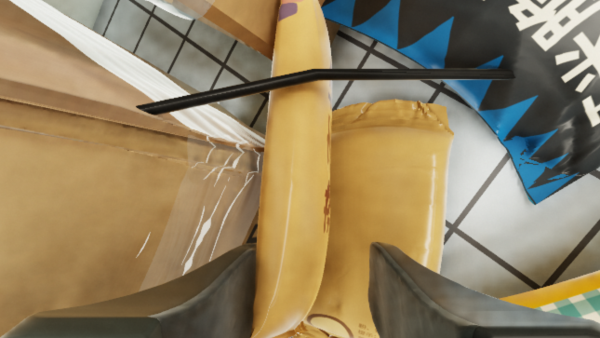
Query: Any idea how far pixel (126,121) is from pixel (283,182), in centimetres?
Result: It's about 4.3 cm.
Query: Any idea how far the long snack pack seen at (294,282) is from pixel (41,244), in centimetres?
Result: It's about 5.9 cm.
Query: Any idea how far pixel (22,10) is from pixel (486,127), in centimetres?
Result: It's about 19.6 cm.
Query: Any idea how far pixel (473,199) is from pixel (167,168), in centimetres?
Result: It's about 12.0 cm.
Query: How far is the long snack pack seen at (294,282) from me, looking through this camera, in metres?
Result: The depth is 0.096 m.
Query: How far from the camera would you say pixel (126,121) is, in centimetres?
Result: Pixel (126,121) sits about 8.4 cm away.
